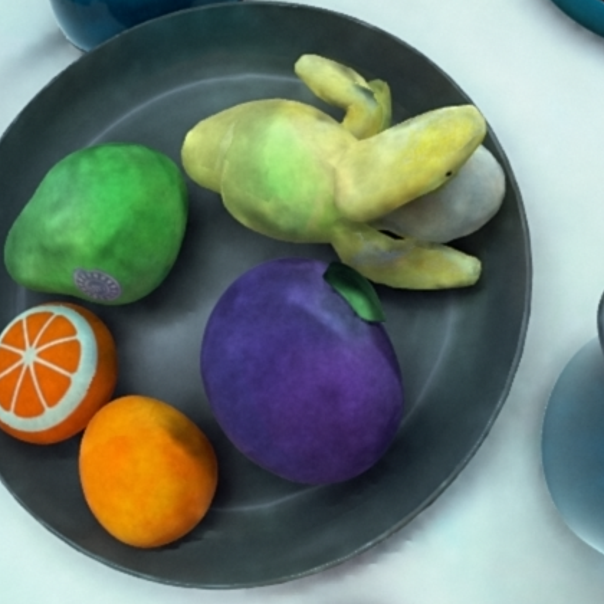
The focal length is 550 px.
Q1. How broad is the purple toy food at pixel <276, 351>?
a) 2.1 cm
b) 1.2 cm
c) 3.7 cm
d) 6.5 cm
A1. d)

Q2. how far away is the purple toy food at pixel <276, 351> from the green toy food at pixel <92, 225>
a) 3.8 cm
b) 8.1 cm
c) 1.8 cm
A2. b)

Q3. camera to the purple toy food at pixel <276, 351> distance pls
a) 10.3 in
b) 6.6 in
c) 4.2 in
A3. b)

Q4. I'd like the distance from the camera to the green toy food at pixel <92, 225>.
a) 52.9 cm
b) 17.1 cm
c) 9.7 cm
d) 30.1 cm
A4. b)

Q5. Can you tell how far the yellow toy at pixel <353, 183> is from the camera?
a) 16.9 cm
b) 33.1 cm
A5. a)

